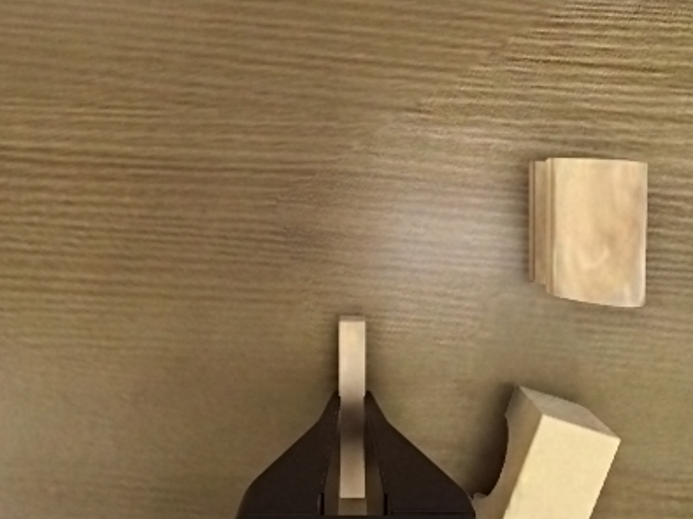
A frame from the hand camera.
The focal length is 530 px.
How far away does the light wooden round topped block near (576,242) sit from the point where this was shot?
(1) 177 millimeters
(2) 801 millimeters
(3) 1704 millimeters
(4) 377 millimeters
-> 1
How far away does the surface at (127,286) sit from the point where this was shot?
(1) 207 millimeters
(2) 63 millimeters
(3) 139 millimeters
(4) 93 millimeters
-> 1
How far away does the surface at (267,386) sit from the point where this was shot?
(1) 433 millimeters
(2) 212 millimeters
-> 2
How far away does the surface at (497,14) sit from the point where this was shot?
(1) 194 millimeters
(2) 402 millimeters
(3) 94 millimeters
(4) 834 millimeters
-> 1
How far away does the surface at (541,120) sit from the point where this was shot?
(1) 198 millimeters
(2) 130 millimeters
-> 1
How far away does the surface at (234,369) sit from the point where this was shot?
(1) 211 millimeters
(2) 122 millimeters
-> 1
